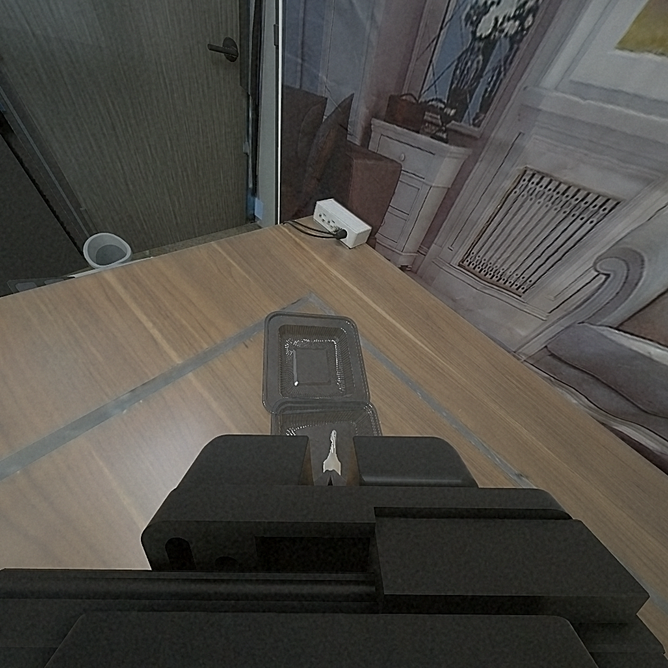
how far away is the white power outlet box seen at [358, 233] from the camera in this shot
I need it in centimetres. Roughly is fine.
~55 centimetres
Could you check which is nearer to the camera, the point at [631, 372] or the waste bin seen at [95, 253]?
The point at [631, 372]
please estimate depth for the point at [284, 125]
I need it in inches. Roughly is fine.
~23 inches
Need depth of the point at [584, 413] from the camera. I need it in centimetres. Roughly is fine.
~49 centimetres
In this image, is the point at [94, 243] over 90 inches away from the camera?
No
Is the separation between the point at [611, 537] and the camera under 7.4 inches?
No
